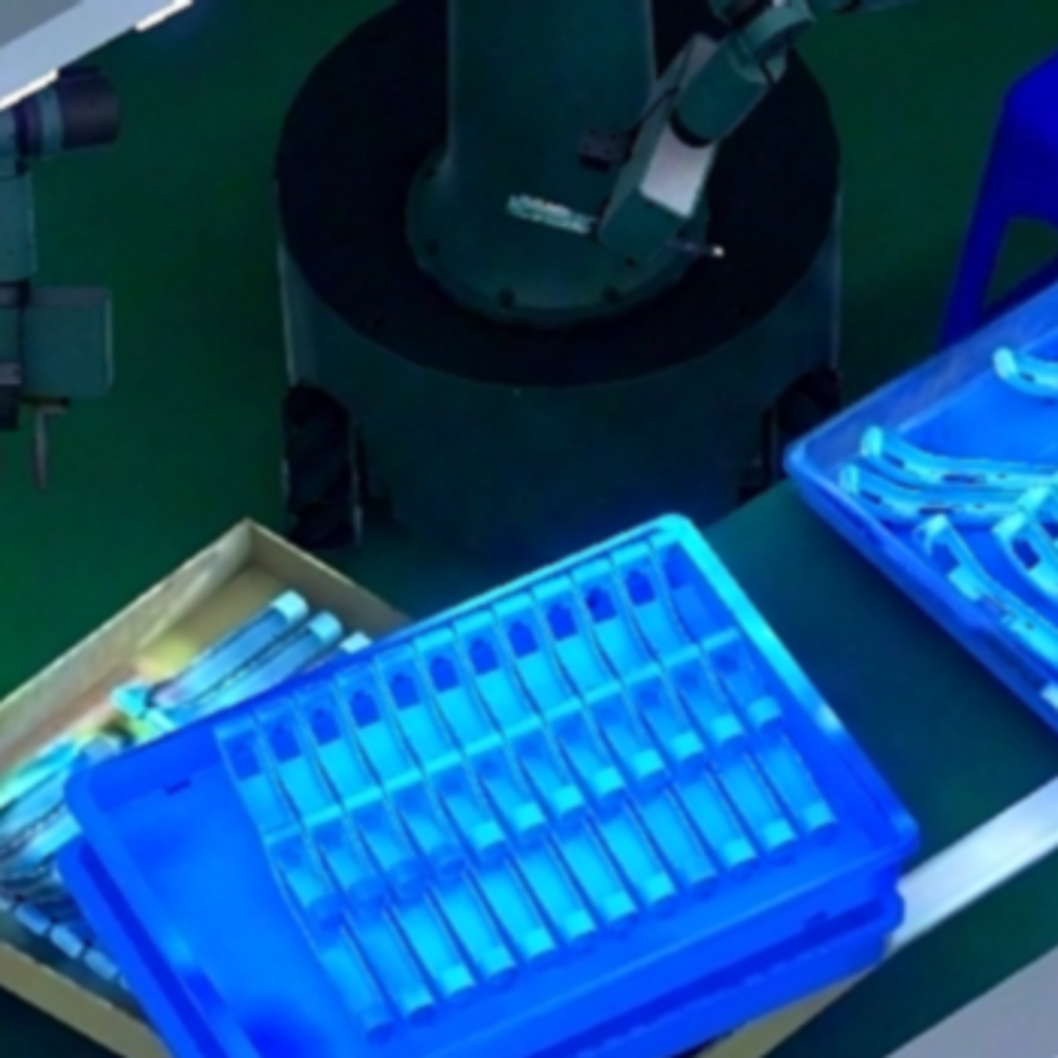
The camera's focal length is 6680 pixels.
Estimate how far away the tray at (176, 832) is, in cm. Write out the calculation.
Physical size ≈ 45.8 cm
Edge pixels: (175, 973), (810, 683)
Apparent size = √((810 - 175)² + (973 - 683)²) = 698 px
Distance = focal length × physical size / apparent size = 6680 × 45.8 / 698 = 438.3 cm
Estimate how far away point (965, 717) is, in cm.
451.3
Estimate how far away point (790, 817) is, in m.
4.27
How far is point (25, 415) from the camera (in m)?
5.82
